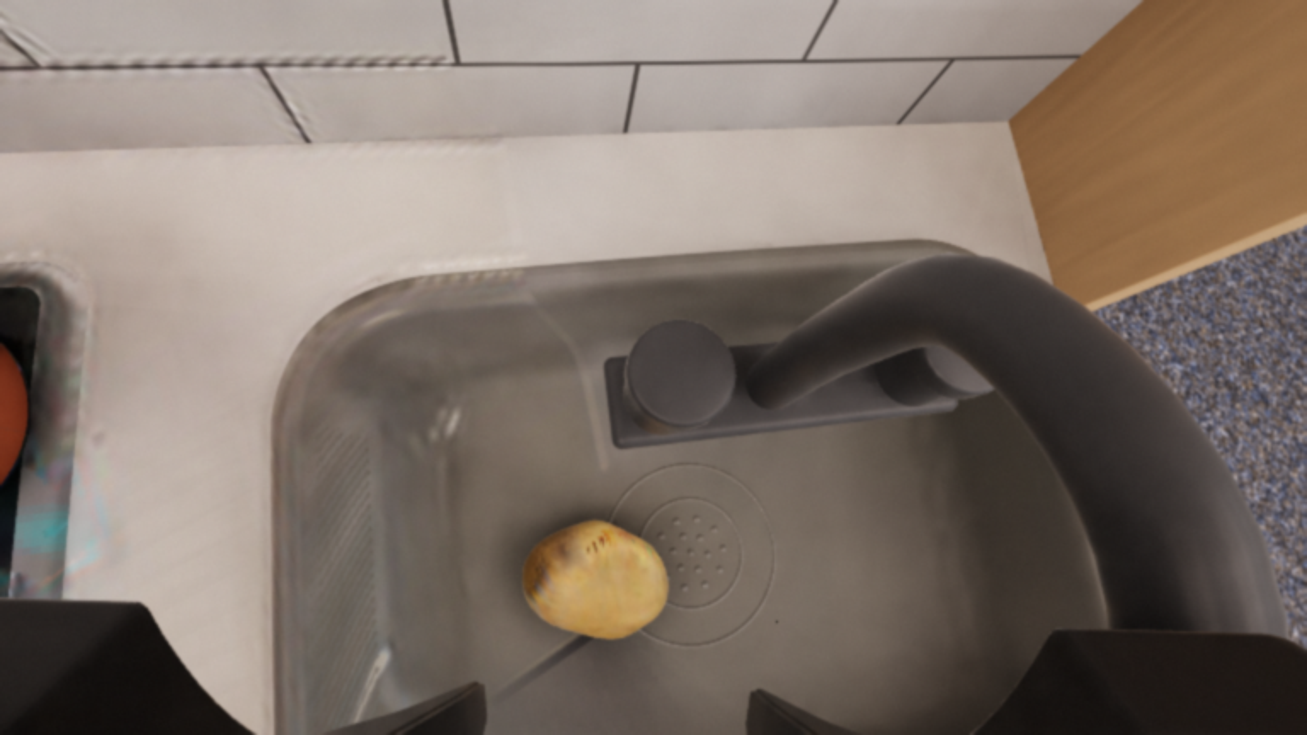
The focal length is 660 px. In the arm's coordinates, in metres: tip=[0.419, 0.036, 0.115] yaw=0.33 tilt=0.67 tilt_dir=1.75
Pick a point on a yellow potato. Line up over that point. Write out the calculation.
Yellow potato: pixel (593, 596)
Where the gripper would land: (593, 639)
Offset right in the image ≈ -0.002 m
Offset up in the image ≈ 0.018 m
Image right, in the arm's axes = (cos(yaw), sin(yaw)) = (cos(0.33), sin(0.33)) = (0.946, 0.324)
Image up, in the arm's axes = (-sin(yaw), cos(yaw)) = (-0.324, 0.946)
Move = offset right · image right + offset up · image up = -0.002 · (0.946, 0.324) + 0.018 · (-0.324, 0.946) = (-0.008, 0.016) m
Goal = tip + move = (0.419, 0.036) + (-0.008, 0.016) = (0.411, 0.052) m
Distance to move = √((-0.008)² + 0.016²) = 0.018 m
Lined up before the move (within 0.02 m)? 0.018 < 0.02, so yes
